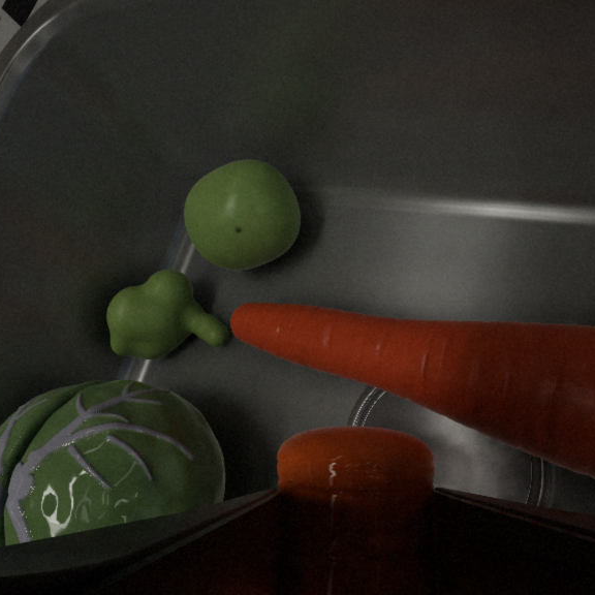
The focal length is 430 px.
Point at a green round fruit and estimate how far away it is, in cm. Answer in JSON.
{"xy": [257, 227], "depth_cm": 12.4}
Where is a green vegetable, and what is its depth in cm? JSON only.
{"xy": [159, 313], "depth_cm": 13.7}
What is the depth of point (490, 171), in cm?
11.6
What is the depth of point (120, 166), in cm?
14.4
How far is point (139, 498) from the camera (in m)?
0.090
